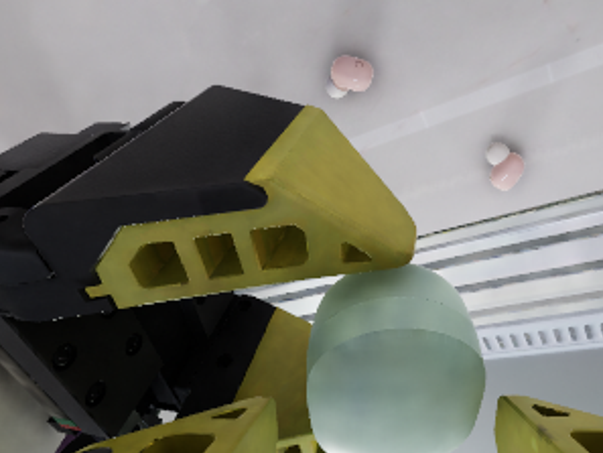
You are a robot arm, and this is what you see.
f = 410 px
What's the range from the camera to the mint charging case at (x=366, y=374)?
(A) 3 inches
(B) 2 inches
A
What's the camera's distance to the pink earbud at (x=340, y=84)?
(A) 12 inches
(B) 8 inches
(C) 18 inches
B
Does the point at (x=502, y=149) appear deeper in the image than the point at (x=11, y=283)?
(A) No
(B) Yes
B
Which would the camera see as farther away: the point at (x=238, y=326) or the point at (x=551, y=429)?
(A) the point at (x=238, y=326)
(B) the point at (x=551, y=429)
A
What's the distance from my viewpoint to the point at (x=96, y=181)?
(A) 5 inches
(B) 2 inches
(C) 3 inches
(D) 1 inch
C
